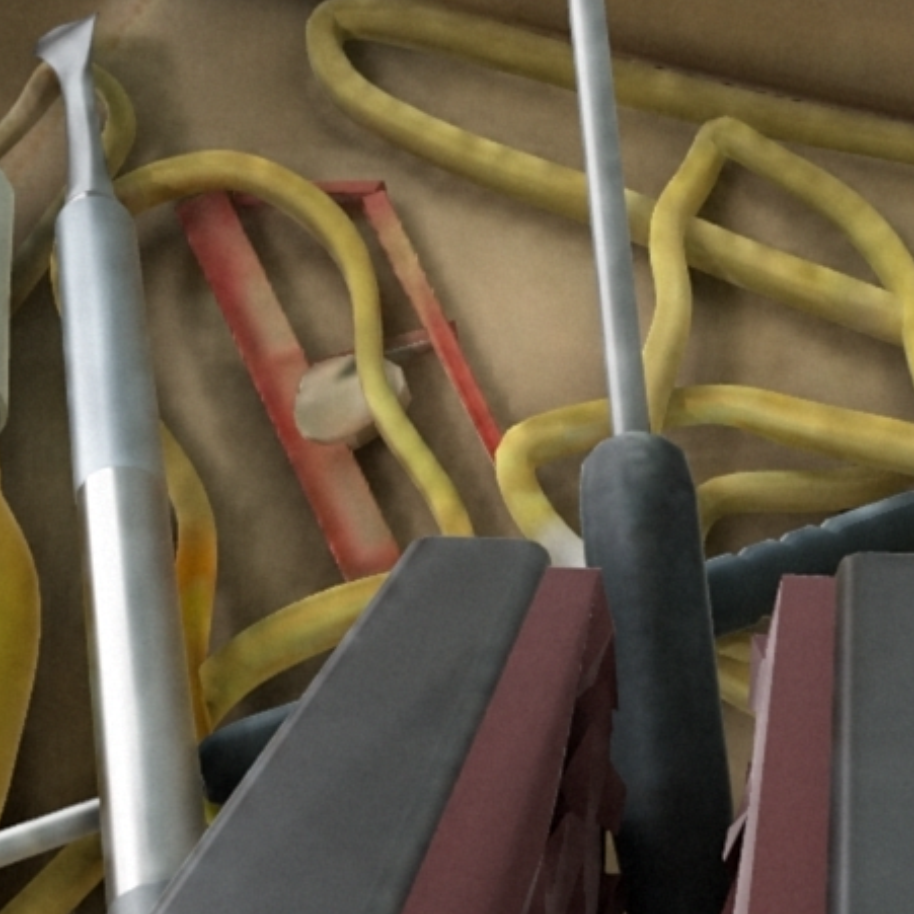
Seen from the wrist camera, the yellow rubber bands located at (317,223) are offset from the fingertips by three centimetres left.
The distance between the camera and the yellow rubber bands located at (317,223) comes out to fourteen centimetres.
